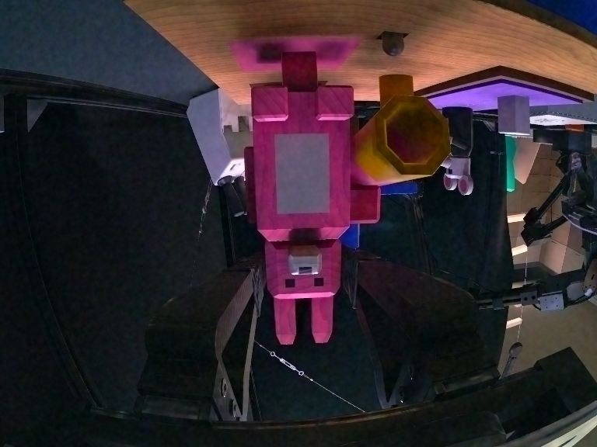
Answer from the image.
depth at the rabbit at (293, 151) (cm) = 11.1
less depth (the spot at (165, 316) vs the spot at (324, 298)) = spot at (165, 316)
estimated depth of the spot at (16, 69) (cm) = 14.1
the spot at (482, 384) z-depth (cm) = 5.8
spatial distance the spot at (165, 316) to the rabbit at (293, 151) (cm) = 7.2
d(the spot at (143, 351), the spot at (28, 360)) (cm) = 20.9
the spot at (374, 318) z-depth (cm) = 11.5
